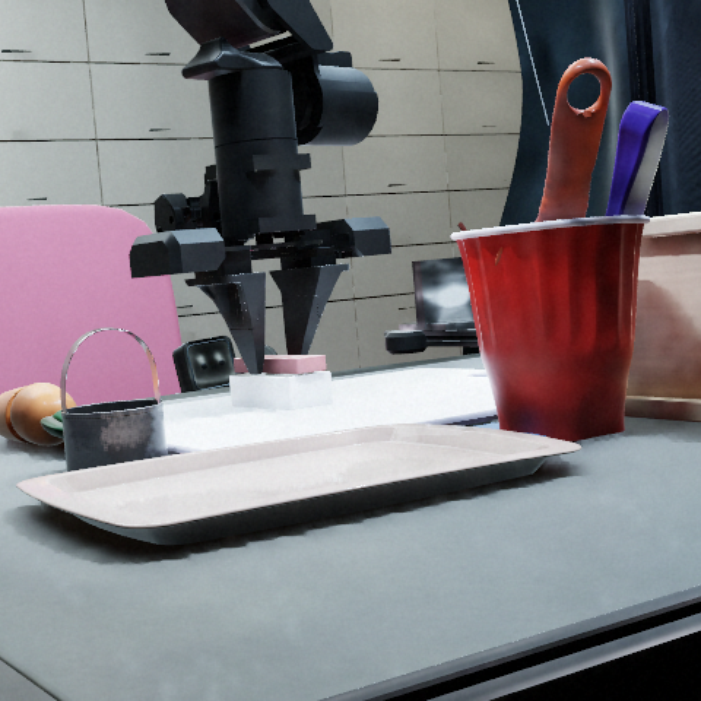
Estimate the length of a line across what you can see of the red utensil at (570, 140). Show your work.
Actual size: about 2.3 cm
Edge pixels: (550, 137), (598, 146)
Apparent size = sqrt((598 - 550)^2 + (146 - 137)^2) = 49 px
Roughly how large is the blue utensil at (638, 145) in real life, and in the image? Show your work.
Actual size: about 5.5 cm
Edge pixels: (621, 216), (649, 103)
Apparent size = sqrt((649 - 621)^2 + (216 - 103)^2) = 116 px
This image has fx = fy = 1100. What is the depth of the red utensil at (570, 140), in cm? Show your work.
Depth = focal length * actual size / apparent size = 1100 * 2.3 / 49 = 51.6 cm
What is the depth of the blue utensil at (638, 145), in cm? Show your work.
Depth = focal length * actual size / apparent size = 1100 * 5.5 / 116 = 52.2 cm
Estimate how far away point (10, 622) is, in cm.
32.1
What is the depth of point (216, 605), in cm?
32.0
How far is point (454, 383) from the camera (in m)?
0.817
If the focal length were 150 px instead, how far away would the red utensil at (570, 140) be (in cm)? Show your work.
Depth = focal length * actual size / apparent size = 150 * 2.3 / 49 = 7.0 cm
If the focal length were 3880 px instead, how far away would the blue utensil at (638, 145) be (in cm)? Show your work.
Depth = focal length * actual size / apparent size = 3880 * 5.5 / 116 = 184.0 cm
